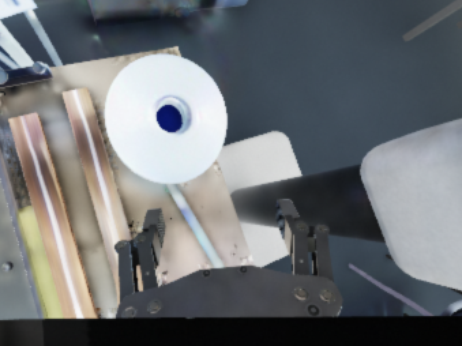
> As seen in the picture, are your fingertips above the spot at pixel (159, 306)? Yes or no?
Yes.
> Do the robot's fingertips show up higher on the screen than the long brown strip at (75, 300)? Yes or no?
Yes.
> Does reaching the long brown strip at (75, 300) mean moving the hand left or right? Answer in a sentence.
To reach the long brown strip at (75, 300), the hand has to go left.
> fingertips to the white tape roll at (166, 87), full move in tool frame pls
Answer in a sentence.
Measured from the fingertips in the end effector's frame, the white tape roll at (166, 87) lies 2.0 in left, 1.1 in up and 7.6 in forward.
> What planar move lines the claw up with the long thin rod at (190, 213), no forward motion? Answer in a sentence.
For a straight-on approach to the long thin rod, shift the end effector 1.2 in left and 5.4 in down.
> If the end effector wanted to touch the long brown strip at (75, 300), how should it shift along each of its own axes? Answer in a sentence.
The TCP reaches the long brown strip at (75, 300) after a tool-frame translation of 6.5 in left, 7.6 in down and 2.9 in forward.
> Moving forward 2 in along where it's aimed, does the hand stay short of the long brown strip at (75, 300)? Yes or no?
Yes
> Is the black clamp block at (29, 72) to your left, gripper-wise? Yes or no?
Yes
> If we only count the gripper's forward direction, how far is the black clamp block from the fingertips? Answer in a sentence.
The fingertips would draw level with the black clamp block after a forward move of 9.2 in.
